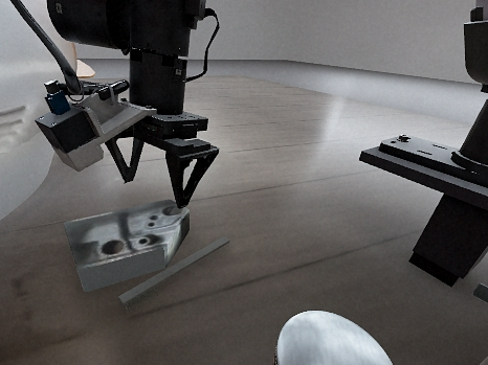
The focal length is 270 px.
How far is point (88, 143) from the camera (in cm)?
22.5
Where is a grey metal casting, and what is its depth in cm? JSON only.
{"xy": [96, 249], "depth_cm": 27.4}
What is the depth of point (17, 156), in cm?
29.0
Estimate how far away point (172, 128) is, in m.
0.250
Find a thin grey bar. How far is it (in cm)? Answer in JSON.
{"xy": [194, 258], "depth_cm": 29.7}
